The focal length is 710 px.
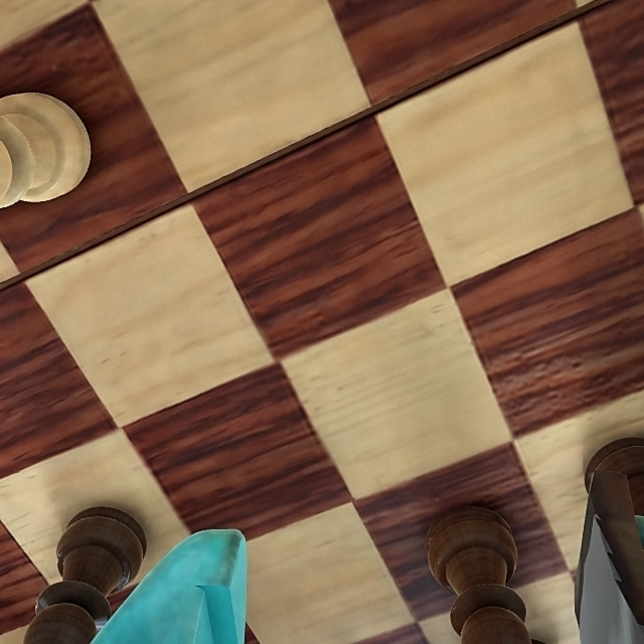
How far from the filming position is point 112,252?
112 mm

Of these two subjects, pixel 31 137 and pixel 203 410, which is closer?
pixel 31 137

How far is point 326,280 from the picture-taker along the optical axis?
0.113 meters

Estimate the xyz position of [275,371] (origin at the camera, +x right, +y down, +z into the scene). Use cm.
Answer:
(-0.8, 0.8, 11.9)

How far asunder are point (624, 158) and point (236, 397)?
0.072 m

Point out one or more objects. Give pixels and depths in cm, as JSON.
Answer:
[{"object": "dark brown pawn", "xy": [467, 561], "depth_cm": 12.0}]

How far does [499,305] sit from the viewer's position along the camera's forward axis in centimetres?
11.4

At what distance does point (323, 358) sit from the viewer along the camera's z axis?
0.387 feet

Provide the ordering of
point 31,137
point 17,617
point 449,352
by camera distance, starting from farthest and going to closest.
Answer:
point 17,617 > point 449,352 > point 31,137

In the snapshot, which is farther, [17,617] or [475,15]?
[17,617]

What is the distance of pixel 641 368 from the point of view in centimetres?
11.8

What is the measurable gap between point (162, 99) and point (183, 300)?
0.031 m

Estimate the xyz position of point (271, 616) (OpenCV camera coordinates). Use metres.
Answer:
(-0.010, 0.057, 0.139)

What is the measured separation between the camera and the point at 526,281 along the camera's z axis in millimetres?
113

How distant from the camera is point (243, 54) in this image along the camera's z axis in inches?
4.00

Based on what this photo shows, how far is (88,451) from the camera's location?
0.412 feet

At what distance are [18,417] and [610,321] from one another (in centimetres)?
10.1
